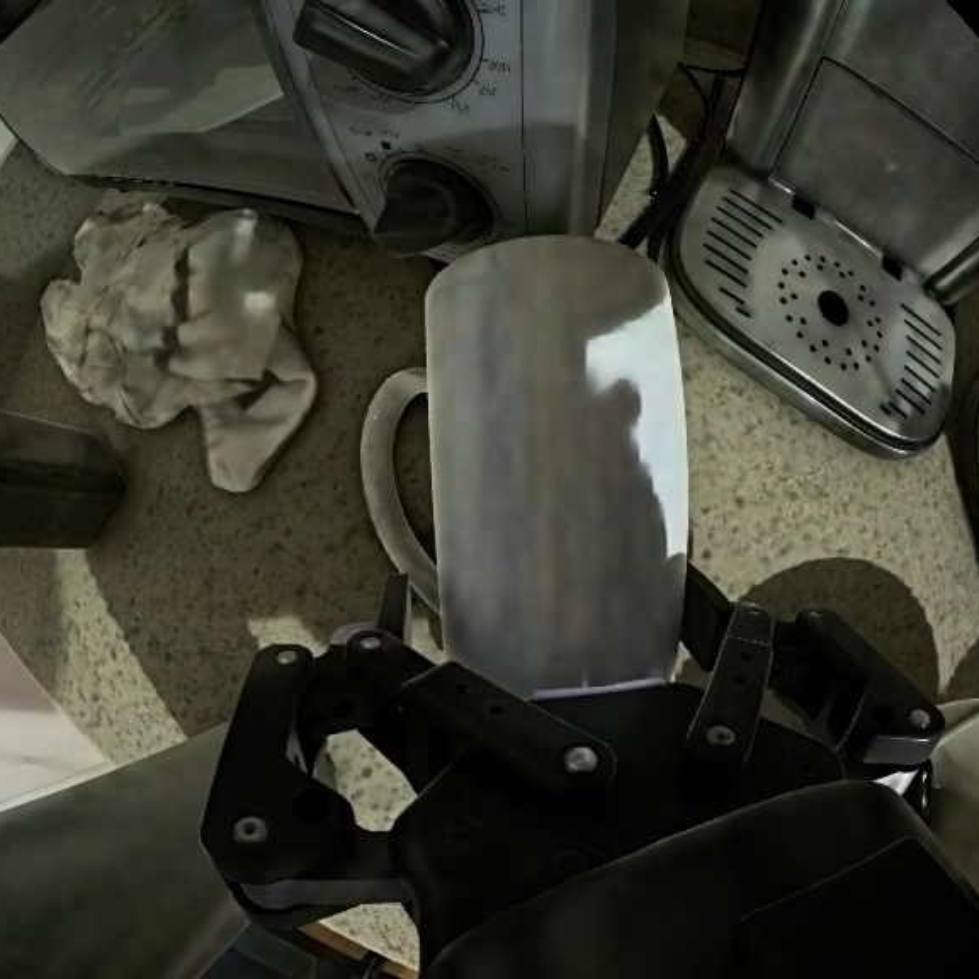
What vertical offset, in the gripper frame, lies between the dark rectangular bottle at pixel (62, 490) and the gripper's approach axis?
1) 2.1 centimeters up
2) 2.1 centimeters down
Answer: 1)
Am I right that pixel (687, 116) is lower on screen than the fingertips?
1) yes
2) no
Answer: 2)
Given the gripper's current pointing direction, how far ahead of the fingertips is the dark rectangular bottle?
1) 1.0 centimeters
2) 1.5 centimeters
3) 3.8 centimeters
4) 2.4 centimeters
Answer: 3)
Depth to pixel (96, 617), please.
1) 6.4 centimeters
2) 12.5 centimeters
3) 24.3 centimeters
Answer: 3)
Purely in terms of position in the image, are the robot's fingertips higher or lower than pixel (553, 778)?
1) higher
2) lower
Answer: 1)
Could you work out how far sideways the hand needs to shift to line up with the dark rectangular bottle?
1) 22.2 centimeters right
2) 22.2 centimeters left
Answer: 2)
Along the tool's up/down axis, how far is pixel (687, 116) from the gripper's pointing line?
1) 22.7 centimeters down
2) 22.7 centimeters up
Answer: 2)
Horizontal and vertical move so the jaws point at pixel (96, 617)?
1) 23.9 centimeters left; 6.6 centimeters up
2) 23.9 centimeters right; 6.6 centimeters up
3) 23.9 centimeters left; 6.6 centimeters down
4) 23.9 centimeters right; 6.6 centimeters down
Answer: 3)
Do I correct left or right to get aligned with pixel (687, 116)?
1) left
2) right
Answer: 2)
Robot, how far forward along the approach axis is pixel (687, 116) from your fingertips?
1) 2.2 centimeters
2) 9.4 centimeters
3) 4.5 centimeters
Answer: 2)
